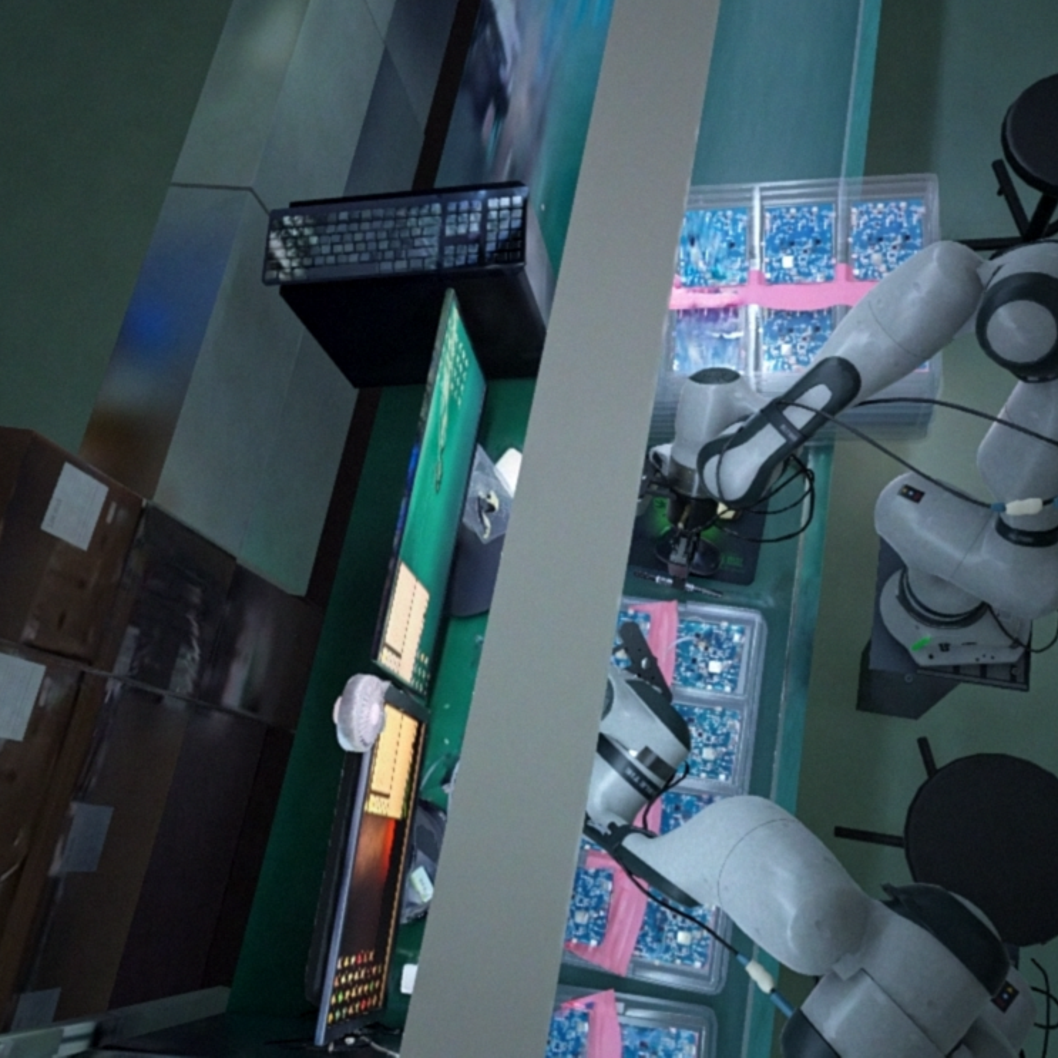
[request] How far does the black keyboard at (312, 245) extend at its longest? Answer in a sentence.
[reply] At its longest, the black keyboard at (312, 245) measures roughly 1.4 ft.
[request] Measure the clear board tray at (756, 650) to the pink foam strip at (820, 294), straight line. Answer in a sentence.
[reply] Between the clear board tray at (756, 650) and the pink foam strip at (820, 294), the distance is 1.9 ft.
